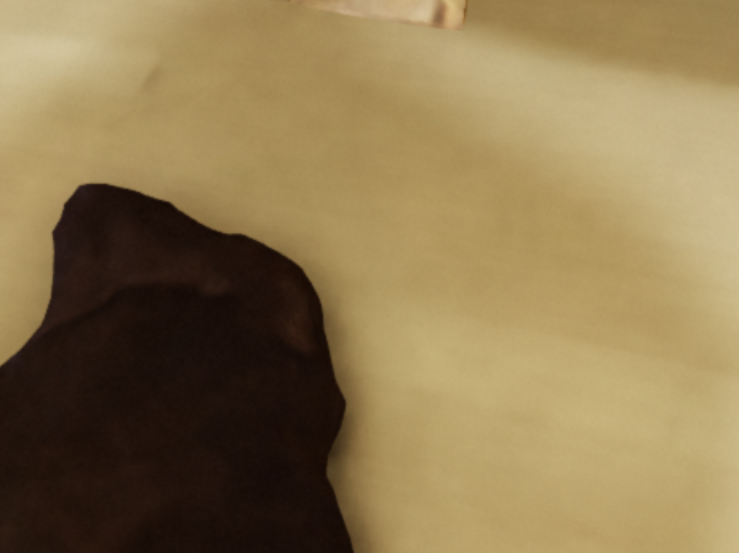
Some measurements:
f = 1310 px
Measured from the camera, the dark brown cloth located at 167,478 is twenty-nine centimetres away.
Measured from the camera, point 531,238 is thirty-four centimetres away.
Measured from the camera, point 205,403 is thirty centimetres away.
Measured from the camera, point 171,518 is twenty-nine centimetres away.
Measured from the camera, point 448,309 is thirty-four centimetres away.
